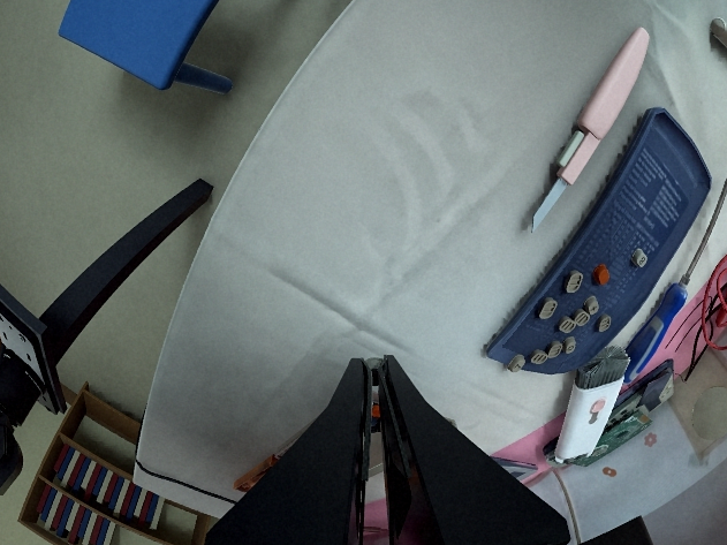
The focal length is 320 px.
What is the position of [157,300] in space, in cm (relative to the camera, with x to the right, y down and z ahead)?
(-66.0, 8.9, 86.4)

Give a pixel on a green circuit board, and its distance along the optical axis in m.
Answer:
(620, 436), 0.214 m

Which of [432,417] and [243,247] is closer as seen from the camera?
[432,417]

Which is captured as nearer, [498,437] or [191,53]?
[498,437]

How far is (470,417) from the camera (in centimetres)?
20.5

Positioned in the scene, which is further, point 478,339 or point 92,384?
point 92,384

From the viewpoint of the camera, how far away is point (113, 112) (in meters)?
0.55

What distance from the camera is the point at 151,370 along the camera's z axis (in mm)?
1075

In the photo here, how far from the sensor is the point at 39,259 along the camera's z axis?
2.544 ft

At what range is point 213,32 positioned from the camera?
477 mm

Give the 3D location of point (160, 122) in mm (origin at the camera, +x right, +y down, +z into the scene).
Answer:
(-474, -350, 577)

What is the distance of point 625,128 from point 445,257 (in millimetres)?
104

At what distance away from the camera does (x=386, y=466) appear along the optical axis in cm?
8.4

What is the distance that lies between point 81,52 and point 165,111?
1.177ft

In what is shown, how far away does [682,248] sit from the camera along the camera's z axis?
0.412 ft

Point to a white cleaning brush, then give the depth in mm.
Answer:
(598, 385), 163 mm

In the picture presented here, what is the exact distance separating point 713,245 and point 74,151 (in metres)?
1.20

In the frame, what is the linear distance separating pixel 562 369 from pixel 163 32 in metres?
0.58

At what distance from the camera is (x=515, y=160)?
10.7 cm

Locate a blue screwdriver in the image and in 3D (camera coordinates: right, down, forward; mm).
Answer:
[642,352], at (192, 55, 154)
